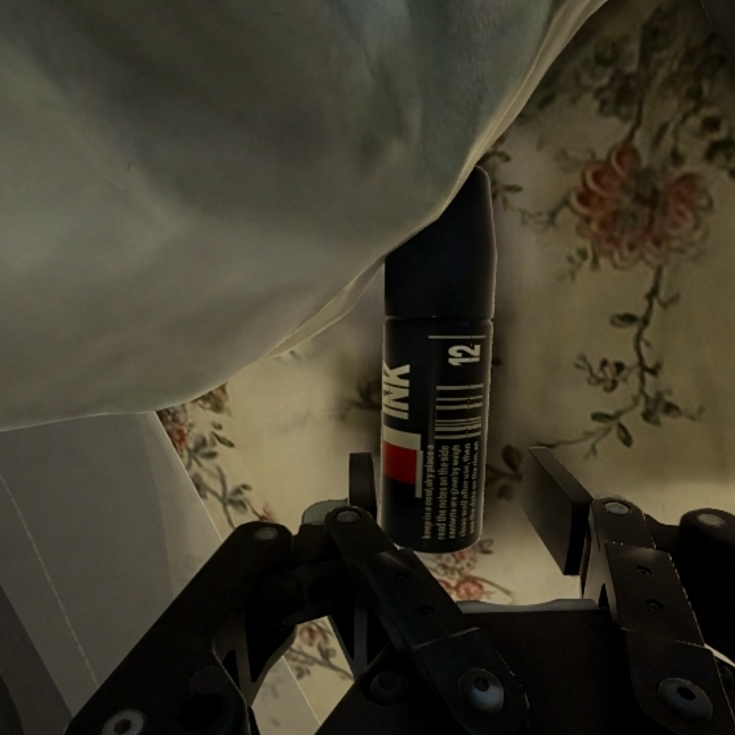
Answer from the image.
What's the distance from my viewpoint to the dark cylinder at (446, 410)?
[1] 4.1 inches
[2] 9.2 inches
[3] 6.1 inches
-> [3]
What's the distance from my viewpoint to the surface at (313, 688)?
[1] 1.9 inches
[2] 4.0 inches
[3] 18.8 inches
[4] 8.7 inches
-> [4]
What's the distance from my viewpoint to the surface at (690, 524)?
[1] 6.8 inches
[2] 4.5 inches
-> [2]
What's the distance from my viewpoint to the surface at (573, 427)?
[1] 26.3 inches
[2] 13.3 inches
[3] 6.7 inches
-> [3]
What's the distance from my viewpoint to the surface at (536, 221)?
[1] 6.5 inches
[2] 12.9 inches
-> [1]
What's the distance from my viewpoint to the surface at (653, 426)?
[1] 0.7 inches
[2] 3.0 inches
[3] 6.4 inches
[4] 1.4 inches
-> [3]
